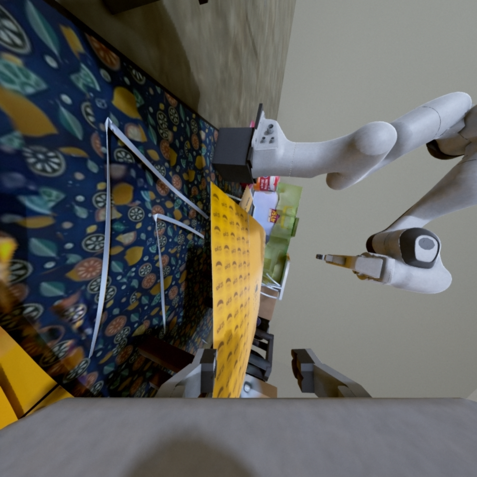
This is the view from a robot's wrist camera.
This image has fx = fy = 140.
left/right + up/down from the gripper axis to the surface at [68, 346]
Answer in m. 0.283 m left, then 0.068 m down
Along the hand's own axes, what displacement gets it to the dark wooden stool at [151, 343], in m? 0.239 m left, then 0.152 m down, then 0.269 m forward
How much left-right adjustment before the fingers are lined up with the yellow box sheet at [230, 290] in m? 0.026 m left
